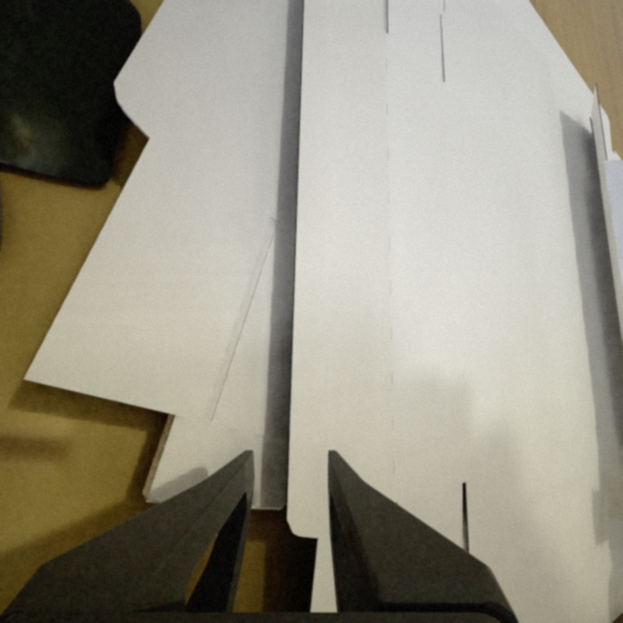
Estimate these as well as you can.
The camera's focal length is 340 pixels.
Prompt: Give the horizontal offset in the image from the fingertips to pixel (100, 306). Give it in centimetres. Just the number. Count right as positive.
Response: -7.1

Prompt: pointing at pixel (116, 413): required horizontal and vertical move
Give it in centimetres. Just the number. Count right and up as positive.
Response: [-8.0, +0.4]

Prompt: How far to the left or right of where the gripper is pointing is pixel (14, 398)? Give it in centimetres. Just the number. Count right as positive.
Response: -11.1

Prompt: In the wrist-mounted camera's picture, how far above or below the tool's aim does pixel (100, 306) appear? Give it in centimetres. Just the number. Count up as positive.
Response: +5.7

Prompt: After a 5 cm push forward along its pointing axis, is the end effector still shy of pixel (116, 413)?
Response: Nope.

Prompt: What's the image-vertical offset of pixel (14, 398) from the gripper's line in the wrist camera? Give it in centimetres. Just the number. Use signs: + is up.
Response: +1.9

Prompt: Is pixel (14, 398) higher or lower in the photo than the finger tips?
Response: Higher.

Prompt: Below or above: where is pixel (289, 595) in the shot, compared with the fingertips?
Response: Below.

